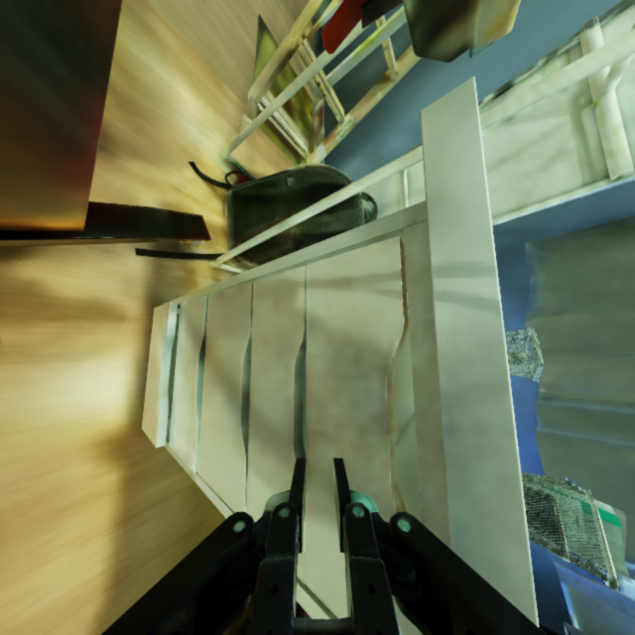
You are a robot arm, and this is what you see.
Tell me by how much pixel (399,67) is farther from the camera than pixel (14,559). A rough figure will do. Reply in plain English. Behind pixel (14,559), at a greater camera distance, sits pixel (399,67), by 20 inches.
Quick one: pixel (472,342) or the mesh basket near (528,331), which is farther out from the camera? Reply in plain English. Checking the mesh basket near (528,331) against pixel (472,342), the farther from the camera turns out to be the mesh basket near (528,331).
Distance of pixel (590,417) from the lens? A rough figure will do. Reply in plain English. In this image, the depth of pixel (590,417) is roughly 18 inches.
